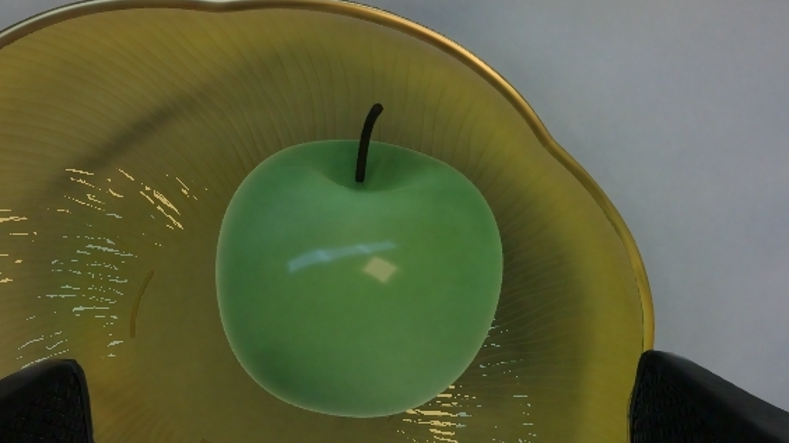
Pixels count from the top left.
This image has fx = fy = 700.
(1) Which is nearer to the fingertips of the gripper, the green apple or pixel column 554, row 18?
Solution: The green apple is closer.
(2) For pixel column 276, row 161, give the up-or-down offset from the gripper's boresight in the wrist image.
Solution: Nudge it 36 mm up.
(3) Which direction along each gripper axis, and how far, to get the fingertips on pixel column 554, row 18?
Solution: Move 54 mm right, 69 mm up and 105 mm forward.
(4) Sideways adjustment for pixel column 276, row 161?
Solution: My estimate is 23 mm left.
